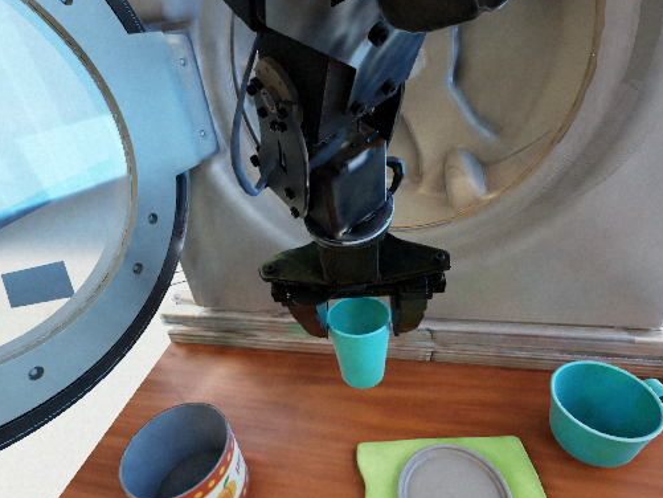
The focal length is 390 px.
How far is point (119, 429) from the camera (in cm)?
31.1
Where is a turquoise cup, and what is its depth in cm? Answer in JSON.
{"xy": [355, 322], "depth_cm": 27.6}
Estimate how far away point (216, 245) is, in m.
0.318
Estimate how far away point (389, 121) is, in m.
0.143
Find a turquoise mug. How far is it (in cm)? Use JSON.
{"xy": [589, 415], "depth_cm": 27.0}
